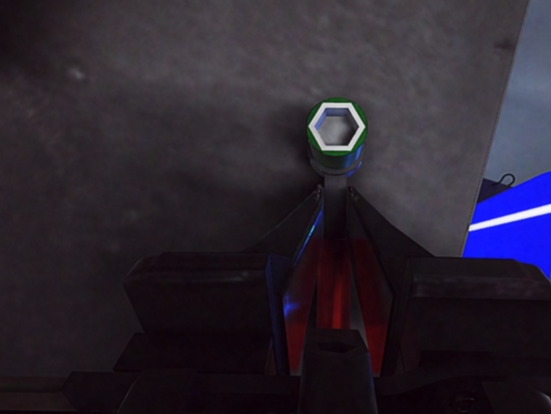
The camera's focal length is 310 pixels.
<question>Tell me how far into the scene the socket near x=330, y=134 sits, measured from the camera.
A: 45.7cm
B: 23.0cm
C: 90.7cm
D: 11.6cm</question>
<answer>D</answer>
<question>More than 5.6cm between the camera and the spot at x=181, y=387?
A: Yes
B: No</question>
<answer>B</answer>
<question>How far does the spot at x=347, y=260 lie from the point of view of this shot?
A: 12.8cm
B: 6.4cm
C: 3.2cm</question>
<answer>A</answer>
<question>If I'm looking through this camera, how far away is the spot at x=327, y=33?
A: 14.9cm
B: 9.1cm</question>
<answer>A</answer>
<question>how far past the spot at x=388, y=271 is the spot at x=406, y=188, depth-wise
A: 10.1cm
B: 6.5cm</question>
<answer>B</answer>
